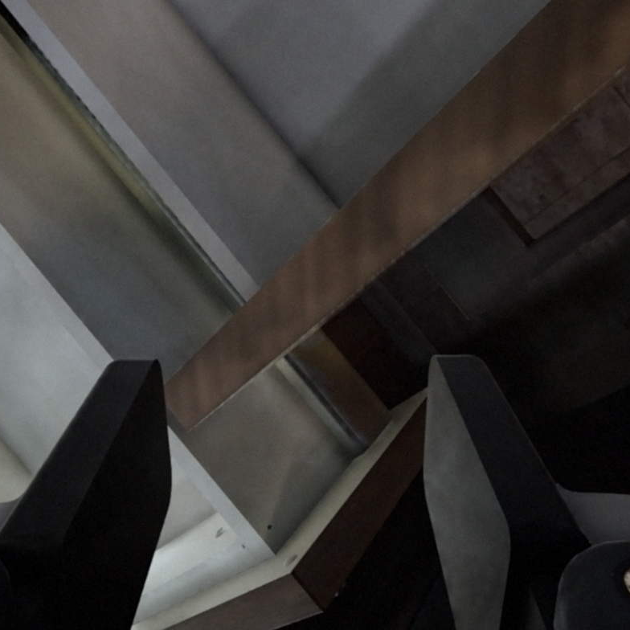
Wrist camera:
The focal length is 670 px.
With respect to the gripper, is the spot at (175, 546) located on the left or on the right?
My answer: left.
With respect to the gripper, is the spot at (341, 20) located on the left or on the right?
My answer: right.
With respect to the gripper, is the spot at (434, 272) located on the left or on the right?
My answer: right.
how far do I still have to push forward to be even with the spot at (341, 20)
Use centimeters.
About 22.0 cm.
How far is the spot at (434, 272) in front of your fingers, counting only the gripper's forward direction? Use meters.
Looks like 0.153 m.
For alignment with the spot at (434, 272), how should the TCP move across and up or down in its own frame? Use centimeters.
You'd move 4.6 cm right and 2.4 cm down.
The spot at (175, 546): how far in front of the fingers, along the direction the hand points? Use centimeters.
Around 27.5 cm to go.
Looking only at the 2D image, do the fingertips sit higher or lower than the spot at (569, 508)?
In the 2D image, the fingertips appear higher than the spot at (569, 508).
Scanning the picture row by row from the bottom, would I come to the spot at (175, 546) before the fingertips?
Yes.
